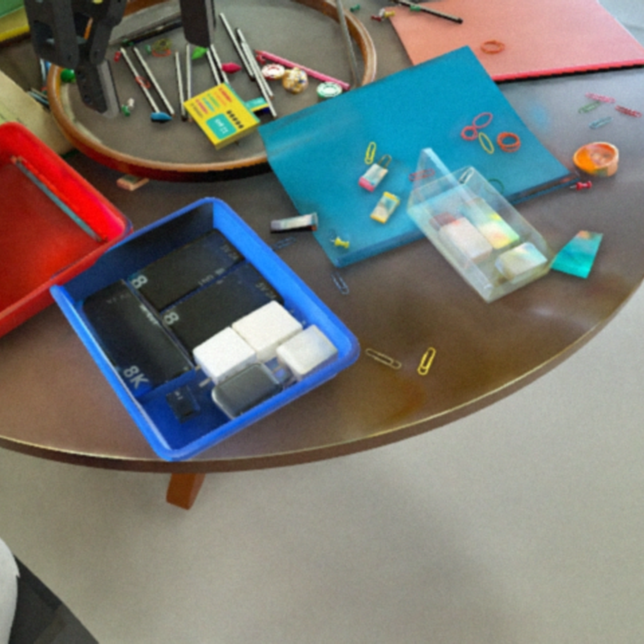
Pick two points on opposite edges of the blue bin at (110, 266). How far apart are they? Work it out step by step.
True span: about 20.7 cm
Opposite edges: (111, 384), (289, 267)
Apparent span = sqrt((289 - 111)^2 + (384 - 267)^2) = 213 px
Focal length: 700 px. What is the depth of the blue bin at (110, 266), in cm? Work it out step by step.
Depth = focal length * true span / apparent span = 700 * 20.7 / 213 = 68.0 cm
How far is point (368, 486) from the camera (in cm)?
136.7
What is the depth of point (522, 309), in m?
0.70
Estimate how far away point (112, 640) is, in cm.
122.3
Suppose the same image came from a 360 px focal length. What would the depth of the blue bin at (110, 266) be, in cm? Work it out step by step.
Depth = focal length * true span / apparent span = 360 * 20.7 / 213 = 35.0 cm
